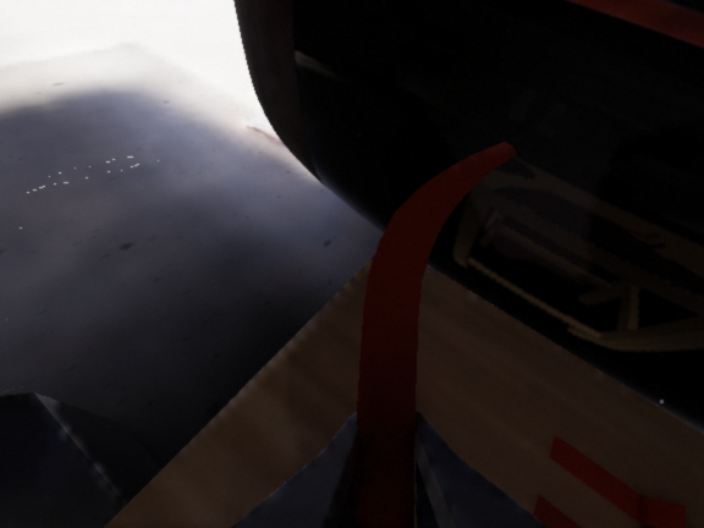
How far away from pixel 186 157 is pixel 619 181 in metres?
1.269

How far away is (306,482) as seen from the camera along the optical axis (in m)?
0.063

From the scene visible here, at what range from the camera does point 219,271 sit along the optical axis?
860 mm

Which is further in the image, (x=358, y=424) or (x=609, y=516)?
(x=609, y=516)

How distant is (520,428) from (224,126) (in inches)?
56.22

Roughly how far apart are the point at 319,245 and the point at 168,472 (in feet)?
2.558

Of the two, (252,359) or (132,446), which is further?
(252,359)

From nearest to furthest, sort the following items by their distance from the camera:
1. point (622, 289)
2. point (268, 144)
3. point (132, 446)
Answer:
point (622, 289) < point (132, 446) < point (268, 144)

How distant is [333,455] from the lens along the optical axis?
0.075 meters

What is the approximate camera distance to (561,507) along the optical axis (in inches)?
6.58

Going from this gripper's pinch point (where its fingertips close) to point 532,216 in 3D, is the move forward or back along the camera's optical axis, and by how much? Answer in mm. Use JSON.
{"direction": "forward", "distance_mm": 149}

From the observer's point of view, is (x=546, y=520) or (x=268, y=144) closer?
(x=546, y=520)

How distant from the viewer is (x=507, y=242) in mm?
293

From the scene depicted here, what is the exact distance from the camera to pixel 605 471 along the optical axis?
0.582 ft

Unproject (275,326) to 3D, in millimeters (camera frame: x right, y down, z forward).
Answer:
(-180, 155, 769)

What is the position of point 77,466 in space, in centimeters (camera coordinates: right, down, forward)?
(-30.7, 23.0, 38.2)

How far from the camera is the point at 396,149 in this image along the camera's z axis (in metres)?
0.324

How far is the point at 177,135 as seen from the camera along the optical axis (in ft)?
4.034

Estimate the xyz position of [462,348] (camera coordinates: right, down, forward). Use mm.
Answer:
(88, 66, 226)

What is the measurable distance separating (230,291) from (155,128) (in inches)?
32.91

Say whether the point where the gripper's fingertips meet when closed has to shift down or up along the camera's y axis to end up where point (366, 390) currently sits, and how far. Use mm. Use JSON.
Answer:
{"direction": "up", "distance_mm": 19}

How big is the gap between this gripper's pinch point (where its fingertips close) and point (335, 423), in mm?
97

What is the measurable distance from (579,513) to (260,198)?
1047 mm

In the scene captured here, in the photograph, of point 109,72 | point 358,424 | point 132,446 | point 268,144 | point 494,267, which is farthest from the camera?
point 109,72

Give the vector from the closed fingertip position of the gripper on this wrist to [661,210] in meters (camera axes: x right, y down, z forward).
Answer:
(0.210, -0.097, 0.083)

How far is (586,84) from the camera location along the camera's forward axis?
19.4 cm

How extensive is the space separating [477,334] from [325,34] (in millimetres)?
336
